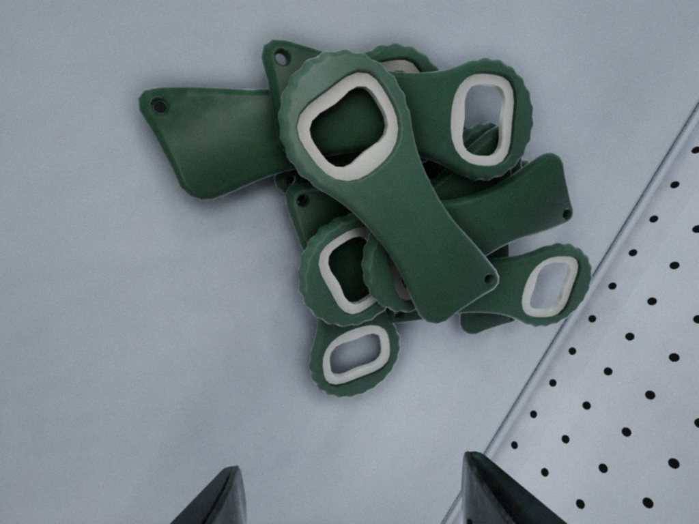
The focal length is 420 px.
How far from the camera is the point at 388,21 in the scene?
0.521 ft

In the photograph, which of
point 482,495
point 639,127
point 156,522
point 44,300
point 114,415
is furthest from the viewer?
point 639,127

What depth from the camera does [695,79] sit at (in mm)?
249

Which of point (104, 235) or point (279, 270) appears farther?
point (279, 270)

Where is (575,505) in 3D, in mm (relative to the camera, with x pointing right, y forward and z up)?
(132, 247, -142)

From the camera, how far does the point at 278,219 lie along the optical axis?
6.52 inches

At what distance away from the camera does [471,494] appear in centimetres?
8.2

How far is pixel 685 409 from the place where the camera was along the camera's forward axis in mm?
225

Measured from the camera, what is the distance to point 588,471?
9.80 inches

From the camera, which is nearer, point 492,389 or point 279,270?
point 279,270

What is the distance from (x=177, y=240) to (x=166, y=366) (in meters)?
0.051

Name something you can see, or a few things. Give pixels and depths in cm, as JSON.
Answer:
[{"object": "green bottle opener", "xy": [541, 208], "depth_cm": 18.6}]

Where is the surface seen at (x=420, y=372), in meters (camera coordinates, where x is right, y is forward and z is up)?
(0.039, 0.230, -0.060)

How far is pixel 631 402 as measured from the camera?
24.5cm

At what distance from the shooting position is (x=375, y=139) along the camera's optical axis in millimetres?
147

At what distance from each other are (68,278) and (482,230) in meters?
0.153

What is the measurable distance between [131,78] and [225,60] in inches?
1.17
